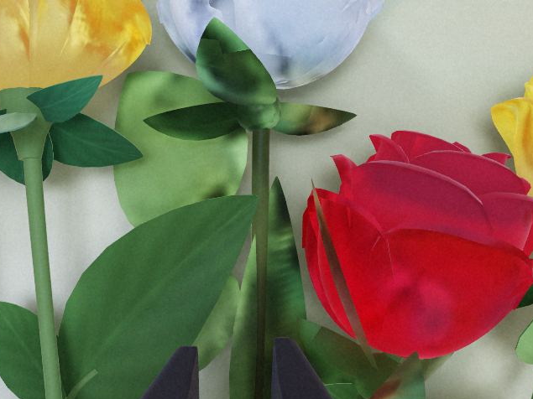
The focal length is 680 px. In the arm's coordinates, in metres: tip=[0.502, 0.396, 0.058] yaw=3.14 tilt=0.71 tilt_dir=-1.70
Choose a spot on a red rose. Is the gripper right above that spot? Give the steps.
Red rose: pixel (424, 221)
Going straight down, the gripper lands at: (212, 354)
Error right in the picture ≈ 0.038 m
Error up in the picture ≈ 0.028 m
Picture right, in the arm's axes = (cos(yaw), sin(yaw)) = (cos(3.14), sin(3.14)) = (-1.000, 0.002)
Picture up, in the arm's axes = (-sin(yaw), cos(yaw)) = (-0.002, -1.000)
Move = error right × picture right + error up × picture up = 0.038 × (-1.000, 0.002) + 0.028 × (-0.002, -1.000) = (-0.038, -0.028) m
Goal = tip + move = (0.502, 0.396) + (-0.038, -0.028) = (0.464, 0.368) m
Length of the move = √((-0.038)² + (-0.028)²) = 0.047 m
Lined up (within 0.02 m)? 0.047 ≥ 0.02, so no
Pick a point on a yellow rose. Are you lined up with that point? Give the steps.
Yellow rose: pixel (27, 48)
Going straight down, the gripper lands at: (212, 354)
Error right in the picture ≈ -0.041 m
Error up in the picture ≈ 0.061 m
Picture right, in the arm's axes = (cos(yaw), sin(yaw)) = (cos(3.14), sin(3.14)) = (-1.000, 0.002)
Picture up, in the arm's axes = (-sin(yaw), cos(yaw)) = (-0.002, -1.000)
Move = error right × picture right + error up × picture up = -0.041 × (-1.000, 0.002) + 0.061 × (-0.002, -1.000) = (0.041, -0.061) m
Goal = tip + move = (0.502, 0.396) + (0.041, -0.061) = (0.543, 0.335) m
Length of the move = √(0.041² + (-0.061)²) = 0.073 m
Lined up (within 0.02 m)? 0.073 ≥ 0.02, so no
